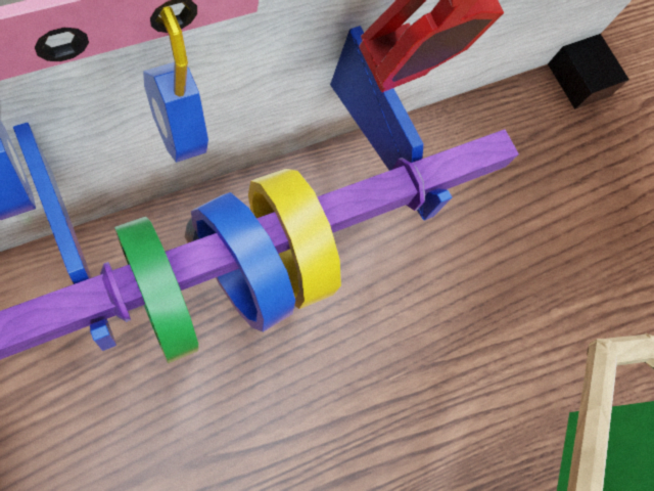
Q1. How far is the blue band at (262, 294) beyond the sunglasses at (444, 25) as seen from the camera (cm)?
A1. 5.3 centimeters

Q2. Which is at a greater distance from the camera, the bar at (346, 212) or the earring at (174, 84)?
A2. the bar

Q3. What's the camera's distance to the green bangle at (175, 319) (cm)?
A3. 25.1 centimeters

Q4. What's the z-distance of the spot at (421, 19) from the camera (cm)?
A4. 20.9 centimeters

Q5. Work out how far the bar at (346, 212) is from the green bangle at (175, 319). Use cm.
A5. 8.4 centimeters

Q6. Which one's nearer, the spot at (319, 422) or the spot at (413, 31)?
A6. the spot at (413, 31)

